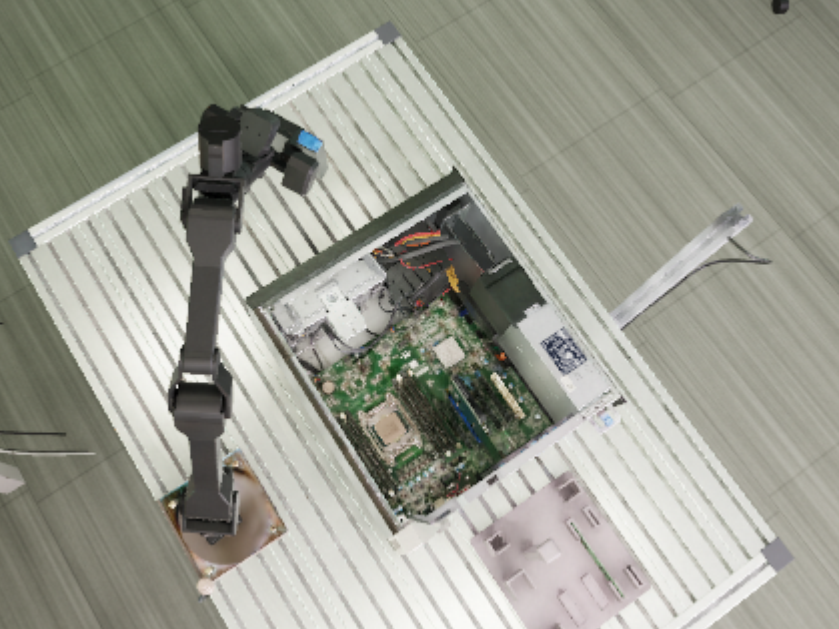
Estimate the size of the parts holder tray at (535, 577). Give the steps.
Real size ~ 20.9 cm
Edge pixels: (508, 602), (612, 528)
Size in pixels = sqrt((612 - 508)**2 + (602 - 528)**2) = 128 px
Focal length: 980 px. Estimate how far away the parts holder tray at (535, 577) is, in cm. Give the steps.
Depth = focal length * real size / size in pixels = 980 * 20.9 / 128 = 160.0 cm
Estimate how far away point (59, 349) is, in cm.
251.9
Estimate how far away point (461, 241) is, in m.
1.628
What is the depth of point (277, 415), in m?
1.684
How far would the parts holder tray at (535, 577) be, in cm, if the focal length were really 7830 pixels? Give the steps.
Depth = focal length * real size / size in pixels = 7830 * 20.9 / 128 = 1278.5 cm
